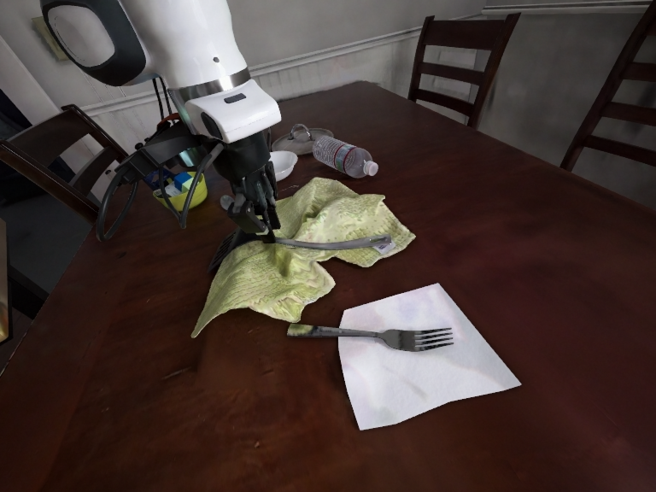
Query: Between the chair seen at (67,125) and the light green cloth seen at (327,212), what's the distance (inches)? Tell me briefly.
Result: Around 36.3 inches, point to point.
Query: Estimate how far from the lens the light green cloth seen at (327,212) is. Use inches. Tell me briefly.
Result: Around 18.8 inches.
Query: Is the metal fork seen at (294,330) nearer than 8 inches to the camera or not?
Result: No.
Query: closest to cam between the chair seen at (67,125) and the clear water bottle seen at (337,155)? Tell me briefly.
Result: The clear water bottle is closer to the camera.
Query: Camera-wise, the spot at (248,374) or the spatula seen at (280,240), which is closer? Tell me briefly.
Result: It's the spot at (248,374).
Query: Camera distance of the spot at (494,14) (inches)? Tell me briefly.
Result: Close to 46.5 inches.
